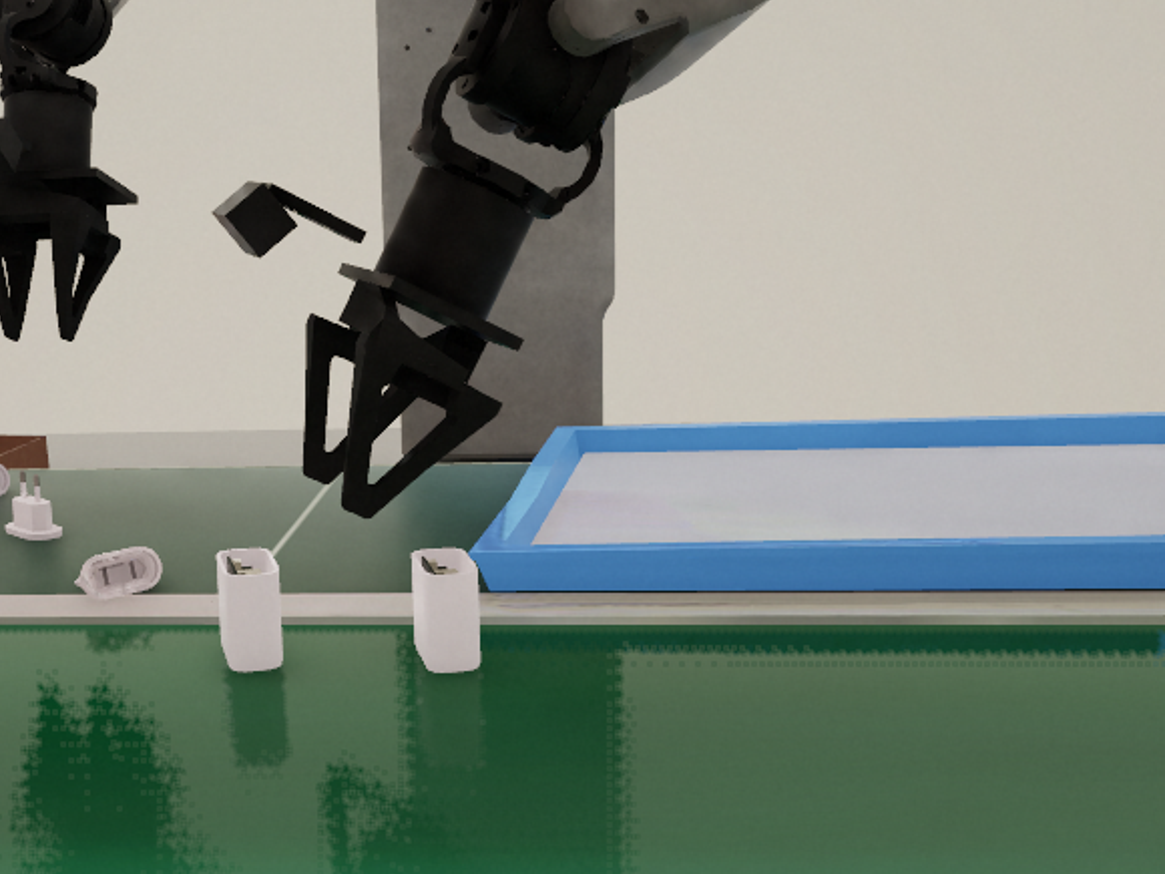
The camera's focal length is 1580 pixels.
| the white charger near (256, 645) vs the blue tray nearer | the white charger |
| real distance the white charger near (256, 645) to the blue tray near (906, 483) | 19.1 inches |
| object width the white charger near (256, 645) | 1.2 inches |
